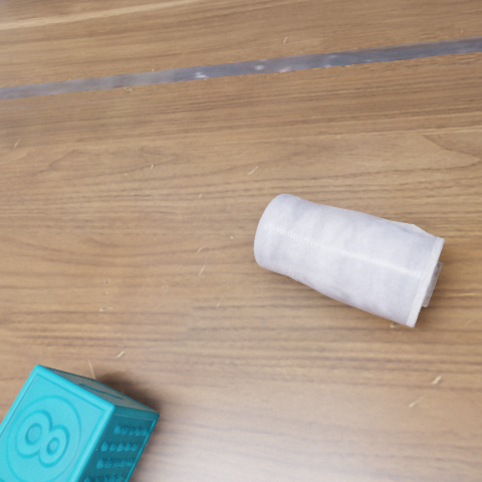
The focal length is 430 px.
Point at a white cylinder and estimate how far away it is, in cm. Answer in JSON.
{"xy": [308, 254], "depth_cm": 22.9}
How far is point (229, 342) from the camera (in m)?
0.265
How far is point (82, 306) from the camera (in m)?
0.298
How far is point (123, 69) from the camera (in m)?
0.398
